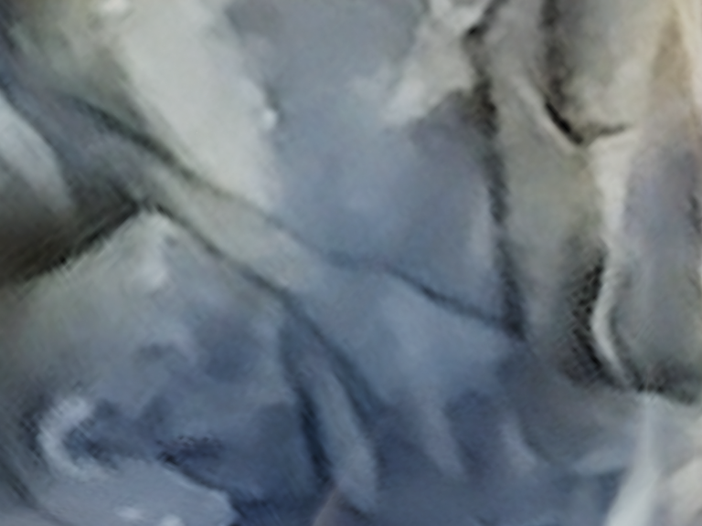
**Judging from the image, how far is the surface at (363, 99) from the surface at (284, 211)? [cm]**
2.3 cm

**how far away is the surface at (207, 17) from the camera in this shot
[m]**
0.139 m

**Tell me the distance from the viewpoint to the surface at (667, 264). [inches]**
5.7 in

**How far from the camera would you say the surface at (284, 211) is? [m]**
0.137 m

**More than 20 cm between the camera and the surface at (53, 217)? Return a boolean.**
False

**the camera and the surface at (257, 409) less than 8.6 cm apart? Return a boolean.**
False

